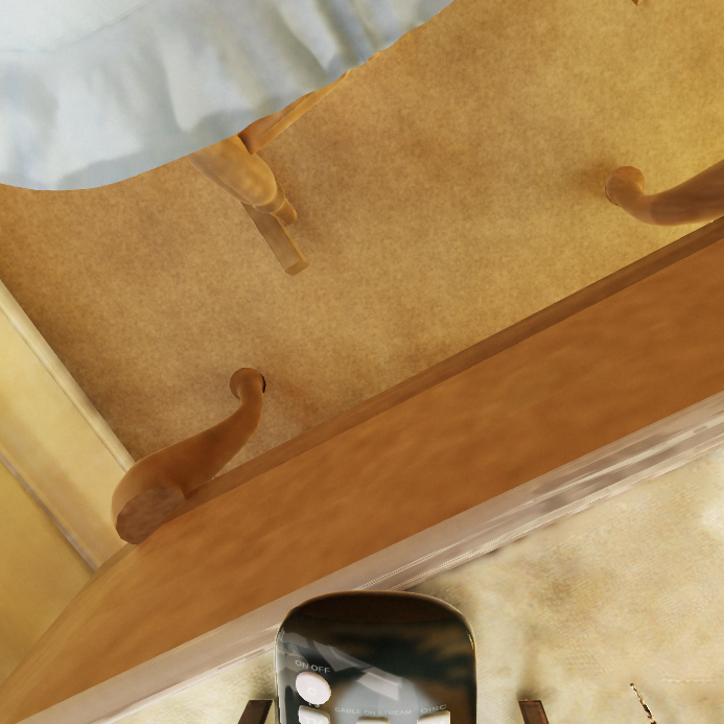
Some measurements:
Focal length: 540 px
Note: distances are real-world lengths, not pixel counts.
As the crow flies, the point at 31,139 to the point at 442,218 is fifty-one centimetres.
From the lens, the point at 619,368 is about twenty-six centimetres away.
Seen from the camera, the point at 47,579 lies at a depth of sixty centimetres.
Comparing the point at 31,139 and the point at 710,163, the more distant object is the point at 710,163.
Comparing how far the point at 168,131 and the point at 442,218 are from the camera, the nearer is the point at 168,131.
The scene depth at the point at 9,512 is sixty centimetres.
A string stretched from the point at 619,368 to the point at 168,131 would measure twenty-three centimetres.
The vector from the point at 710,163 to the point at 9,512 has a length of eighty-eight centimetres.
